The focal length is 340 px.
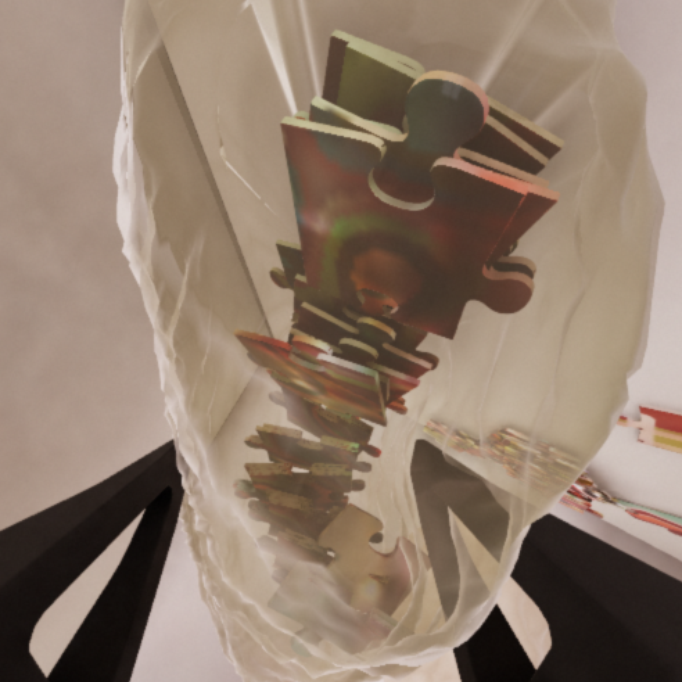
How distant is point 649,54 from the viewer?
7.1 cm

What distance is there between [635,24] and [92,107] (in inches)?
5.44

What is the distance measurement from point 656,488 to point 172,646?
440mm

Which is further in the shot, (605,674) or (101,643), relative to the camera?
(101,643)

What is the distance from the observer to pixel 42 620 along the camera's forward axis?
205mm

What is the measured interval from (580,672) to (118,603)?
9.1 cm

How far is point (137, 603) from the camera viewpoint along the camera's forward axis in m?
0.07

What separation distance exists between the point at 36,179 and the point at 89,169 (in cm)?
1.8

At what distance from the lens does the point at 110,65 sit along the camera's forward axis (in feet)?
0.35

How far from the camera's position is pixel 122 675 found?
0.225ft

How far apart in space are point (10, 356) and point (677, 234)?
0.21 m

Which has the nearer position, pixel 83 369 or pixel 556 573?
pixel 556 573

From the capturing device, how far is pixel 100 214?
0.12 meters

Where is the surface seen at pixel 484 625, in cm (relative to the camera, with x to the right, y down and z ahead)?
(3.3, 6.8, 8.1)

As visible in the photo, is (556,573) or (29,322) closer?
(556,573)

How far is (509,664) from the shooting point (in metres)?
0.08

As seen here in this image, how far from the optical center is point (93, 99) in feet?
0.34

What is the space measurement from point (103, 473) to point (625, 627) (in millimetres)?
246

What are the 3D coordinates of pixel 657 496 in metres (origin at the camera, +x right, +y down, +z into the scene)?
(0.219, 0.112, 0.257)

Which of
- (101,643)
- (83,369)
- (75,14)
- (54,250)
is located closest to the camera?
(101,643)

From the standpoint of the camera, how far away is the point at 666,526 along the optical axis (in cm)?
29.6

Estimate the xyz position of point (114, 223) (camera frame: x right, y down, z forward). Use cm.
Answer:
(-9.2, -4.6, 13.1)

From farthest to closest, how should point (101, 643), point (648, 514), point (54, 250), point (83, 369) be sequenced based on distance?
1. point (648, 514)
2. point (83, 369)
3. point (54, 250)
4. point (101, 643)
